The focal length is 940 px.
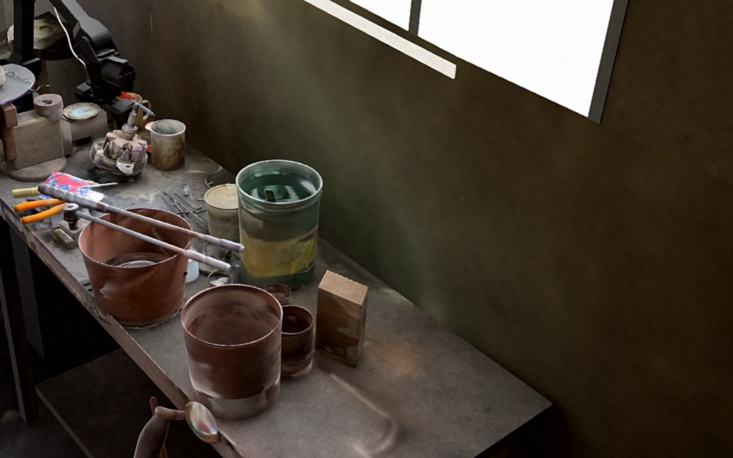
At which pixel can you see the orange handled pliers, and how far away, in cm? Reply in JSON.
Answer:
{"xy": [26, 207], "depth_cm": 205.0}

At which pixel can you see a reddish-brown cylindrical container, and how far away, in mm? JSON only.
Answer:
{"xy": [235, 350], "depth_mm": 1530}

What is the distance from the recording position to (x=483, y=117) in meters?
1.654

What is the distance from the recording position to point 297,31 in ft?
6.698

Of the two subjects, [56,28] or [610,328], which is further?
[56,28]

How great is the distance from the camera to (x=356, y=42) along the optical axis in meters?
1.880

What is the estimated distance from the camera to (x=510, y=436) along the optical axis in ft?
5.447

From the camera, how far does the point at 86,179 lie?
7.436ft

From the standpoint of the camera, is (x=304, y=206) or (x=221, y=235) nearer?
(x=304, y=206)

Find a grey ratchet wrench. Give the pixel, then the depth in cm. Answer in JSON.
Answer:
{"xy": [71, 217], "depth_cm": 184.2}

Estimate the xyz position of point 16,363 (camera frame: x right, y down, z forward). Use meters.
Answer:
(-0.974, 0.375, 2.602)

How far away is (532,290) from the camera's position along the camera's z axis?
169.8 cm

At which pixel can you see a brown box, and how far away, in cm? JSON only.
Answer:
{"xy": [347, 299], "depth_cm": 169.4}

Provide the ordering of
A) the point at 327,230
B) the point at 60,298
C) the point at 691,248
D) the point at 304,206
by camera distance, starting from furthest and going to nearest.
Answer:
the point at 60,298 > the point at 327,230 > the point at 304,206 > the point at 691,248

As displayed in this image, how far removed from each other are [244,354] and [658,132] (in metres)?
0.740

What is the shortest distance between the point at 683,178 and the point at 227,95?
132.2cm

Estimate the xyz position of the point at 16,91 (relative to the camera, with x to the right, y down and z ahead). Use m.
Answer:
(-0.810, -0.319, 2.168)

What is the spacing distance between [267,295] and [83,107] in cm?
96.0

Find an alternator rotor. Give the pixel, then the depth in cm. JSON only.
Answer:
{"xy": [119, 148], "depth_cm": 220.0}

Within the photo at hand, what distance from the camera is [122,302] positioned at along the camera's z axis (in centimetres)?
176.9

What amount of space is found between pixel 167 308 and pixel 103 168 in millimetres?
548

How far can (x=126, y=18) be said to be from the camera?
275.2 cm

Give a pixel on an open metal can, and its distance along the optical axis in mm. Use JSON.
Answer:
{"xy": [170, 144], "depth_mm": 2288}
